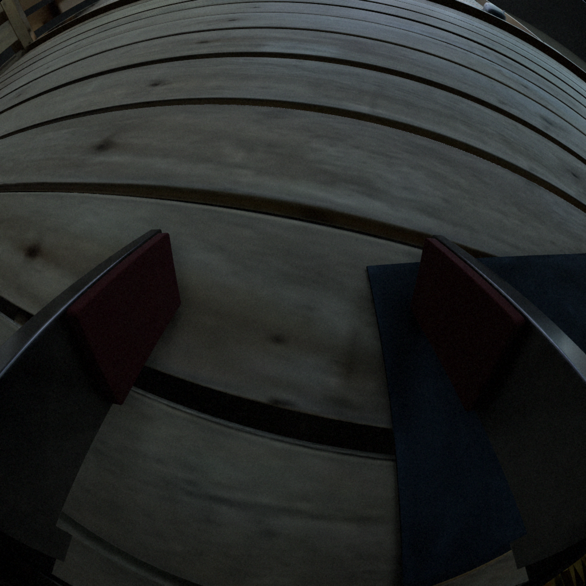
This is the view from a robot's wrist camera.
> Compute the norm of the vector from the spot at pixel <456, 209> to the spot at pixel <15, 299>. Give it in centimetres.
20.3 cm
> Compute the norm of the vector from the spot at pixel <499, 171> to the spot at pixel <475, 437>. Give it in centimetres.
12.9 cm
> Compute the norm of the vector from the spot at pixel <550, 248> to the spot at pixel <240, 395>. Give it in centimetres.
15.1 cm
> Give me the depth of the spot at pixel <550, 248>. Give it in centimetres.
9.7 cm
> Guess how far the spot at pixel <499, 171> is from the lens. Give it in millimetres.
113 mm
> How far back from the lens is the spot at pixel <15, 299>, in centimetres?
8.8 cm
